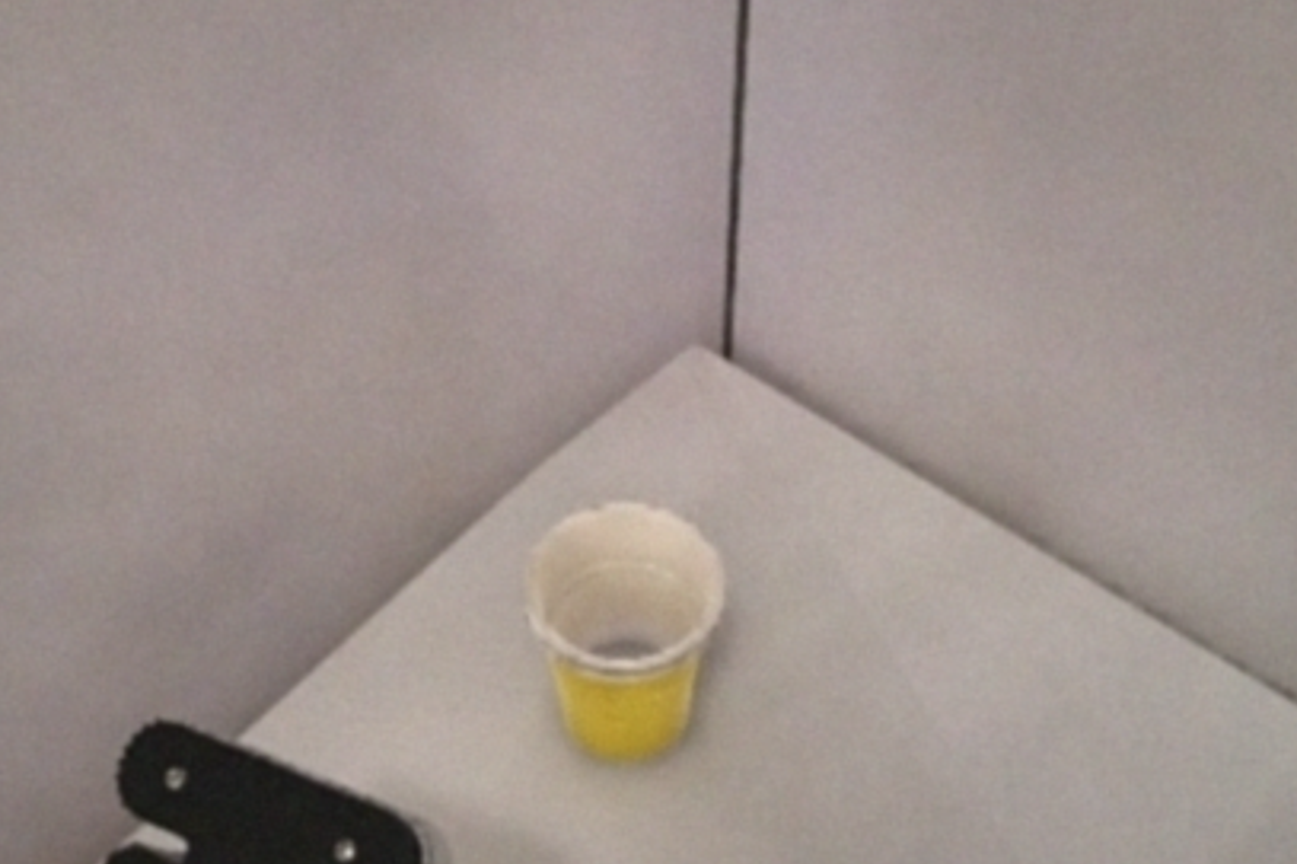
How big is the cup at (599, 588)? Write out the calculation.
Physical size: about 7.3 cm
Endpoints: (523, 588), (726, 588)
Size in pixels = 726 - 523 = 203 px
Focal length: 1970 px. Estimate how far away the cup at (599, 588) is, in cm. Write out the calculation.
Distance = focal length * physical size / size in pixels = 1970 * 7.3 / 203 = 70.8 cm
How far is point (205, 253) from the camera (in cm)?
62.4
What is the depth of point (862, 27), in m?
0.712
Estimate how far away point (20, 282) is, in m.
0.575
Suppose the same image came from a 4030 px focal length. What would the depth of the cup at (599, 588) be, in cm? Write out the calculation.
Distance = focal length * physical size / size in pixels = 4030 * 7.3 / 203 = 144.9 cm
